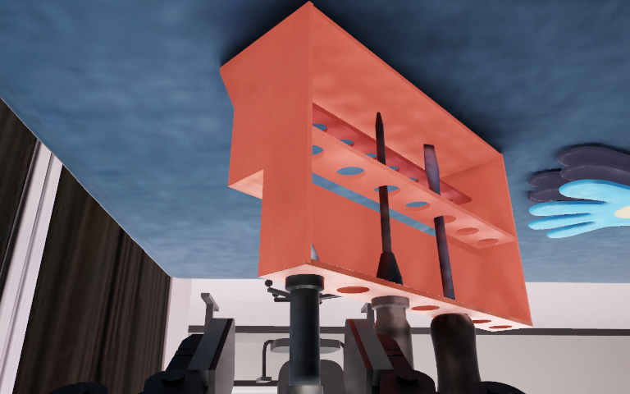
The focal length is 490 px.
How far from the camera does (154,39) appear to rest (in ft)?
0.705

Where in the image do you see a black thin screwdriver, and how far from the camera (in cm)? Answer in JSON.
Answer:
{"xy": [301, 318], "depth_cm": 15.9}

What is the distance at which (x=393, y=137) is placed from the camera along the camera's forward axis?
0.284 meters

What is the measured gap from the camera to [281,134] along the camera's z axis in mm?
181

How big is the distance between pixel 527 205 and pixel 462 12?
0.234 meters

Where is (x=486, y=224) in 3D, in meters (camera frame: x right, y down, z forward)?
(0.091, 0.015, 0.260)

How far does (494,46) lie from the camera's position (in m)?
0.219

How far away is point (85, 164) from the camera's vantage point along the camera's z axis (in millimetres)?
324

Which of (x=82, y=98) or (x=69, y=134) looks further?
(x=69, y=134)

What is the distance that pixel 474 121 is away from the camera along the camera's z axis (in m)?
0.276

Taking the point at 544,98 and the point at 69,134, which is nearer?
the point at 544,98

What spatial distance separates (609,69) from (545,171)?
11.1cm

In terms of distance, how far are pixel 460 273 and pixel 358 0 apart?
0.155 meters

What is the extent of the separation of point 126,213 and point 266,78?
0.838ft

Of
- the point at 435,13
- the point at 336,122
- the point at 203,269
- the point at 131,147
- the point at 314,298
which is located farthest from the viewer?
the point at 203,269

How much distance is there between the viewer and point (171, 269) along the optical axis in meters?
0.568

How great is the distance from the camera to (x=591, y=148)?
300 millimetres

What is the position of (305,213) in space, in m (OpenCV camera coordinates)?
(-0.003, 0.005, 0.159)
